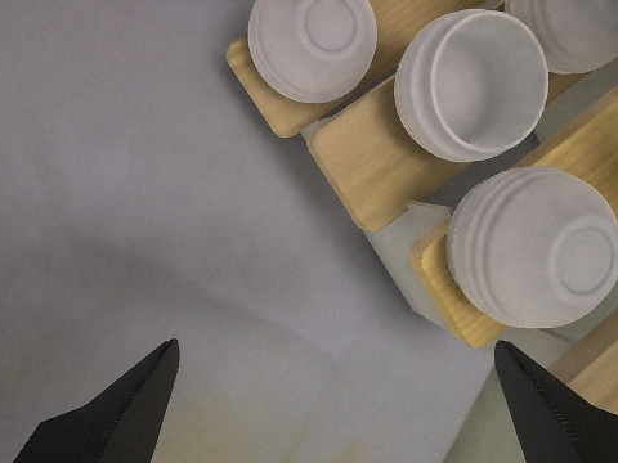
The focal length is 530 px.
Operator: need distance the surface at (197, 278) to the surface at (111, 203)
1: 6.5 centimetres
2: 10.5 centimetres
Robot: 1
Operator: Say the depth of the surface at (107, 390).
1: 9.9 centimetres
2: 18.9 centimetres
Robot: 1
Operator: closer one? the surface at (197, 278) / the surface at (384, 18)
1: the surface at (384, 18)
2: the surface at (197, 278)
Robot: 1
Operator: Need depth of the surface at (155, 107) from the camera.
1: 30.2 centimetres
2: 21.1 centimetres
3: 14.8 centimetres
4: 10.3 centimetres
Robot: 1
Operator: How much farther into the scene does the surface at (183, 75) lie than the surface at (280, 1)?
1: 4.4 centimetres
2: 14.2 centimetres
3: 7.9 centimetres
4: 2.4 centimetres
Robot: 3
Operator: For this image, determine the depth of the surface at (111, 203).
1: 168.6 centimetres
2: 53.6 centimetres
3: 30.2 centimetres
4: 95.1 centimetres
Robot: 3
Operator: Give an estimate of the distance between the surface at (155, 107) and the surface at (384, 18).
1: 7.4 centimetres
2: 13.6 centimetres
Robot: 2
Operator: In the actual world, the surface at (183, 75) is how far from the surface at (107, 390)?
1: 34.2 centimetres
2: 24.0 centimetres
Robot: 2
